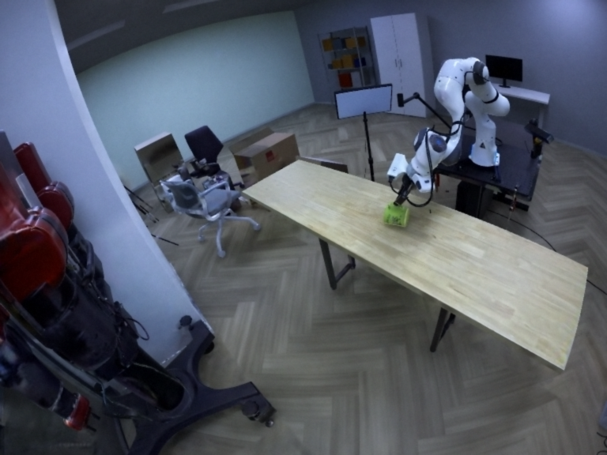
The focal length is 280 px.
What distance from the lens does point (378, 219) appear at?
1255 millimetres

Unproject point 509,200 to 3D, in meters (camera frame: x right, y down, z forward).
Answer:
(1.928, -0.255, 2.068)

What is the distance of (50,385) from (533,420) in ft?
6.310

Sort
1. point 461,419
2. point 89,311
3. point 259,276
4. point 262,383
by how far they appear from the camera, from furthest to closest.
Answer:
point 259,276 → point 262,383 → point 461,419 → point 89,311

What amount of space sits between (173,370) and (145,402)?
269 millimetres

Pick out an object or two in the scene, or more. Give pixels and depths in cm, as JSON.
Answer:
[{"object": "green mug", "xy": [401, 212], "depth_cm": 113.1}, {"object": "grey chair", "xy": [204, 201], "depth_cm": 208.1}]

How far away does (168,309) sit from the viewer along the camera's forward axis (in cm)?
147.9

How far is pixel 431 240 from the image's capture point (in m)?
1.065

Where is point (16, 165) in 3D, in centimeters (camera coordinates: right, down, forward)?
(-91.0, -19.6, 51.2)

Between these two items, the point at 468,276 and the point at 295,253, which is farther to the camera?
the point at 295,253

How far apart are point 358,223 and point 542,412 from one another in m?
1.452

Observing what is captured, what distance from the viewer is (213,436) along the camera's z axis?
1.158 m

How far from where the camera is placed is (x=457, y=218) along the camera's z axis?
113.1 centimetres

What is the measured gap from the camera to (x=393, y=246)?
109.6 cm

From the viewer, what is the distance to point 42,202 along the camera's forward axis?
65.4cm

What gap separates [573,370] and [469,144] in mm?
1580

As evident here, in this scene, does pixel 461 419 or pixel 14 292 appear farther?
pixel 461 419

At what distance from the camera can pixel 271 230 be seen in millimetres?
2599
